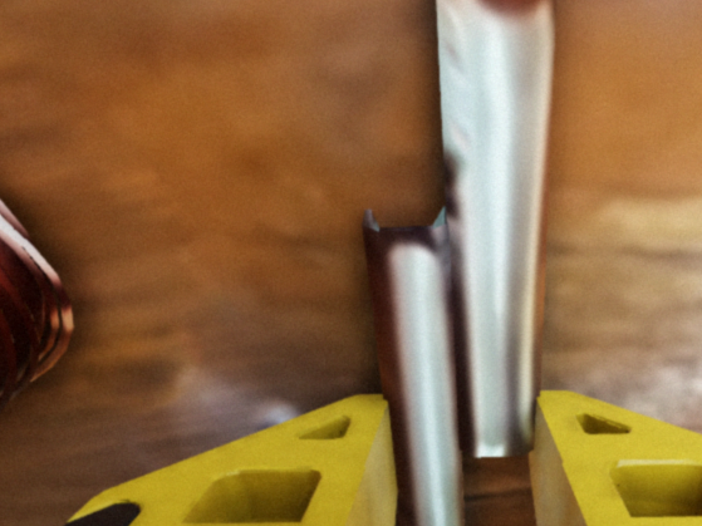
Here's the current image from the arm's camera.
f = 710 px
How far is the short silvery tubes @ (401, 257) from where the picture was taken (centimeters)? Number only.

7.5

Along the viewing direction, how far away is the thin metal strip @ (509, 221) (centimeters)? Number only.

7.1

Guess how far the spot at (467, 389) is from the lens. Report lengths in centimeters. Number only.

8.5

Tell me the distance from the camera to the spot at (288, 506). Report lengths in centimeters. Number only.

7.7

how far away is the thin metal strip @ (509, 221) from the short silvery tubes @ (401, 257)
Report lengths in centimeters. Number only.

1.2

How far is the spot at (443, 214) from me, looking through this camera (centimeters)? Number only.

7.7

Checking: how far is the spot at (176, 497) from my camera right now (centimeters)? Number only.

7.0

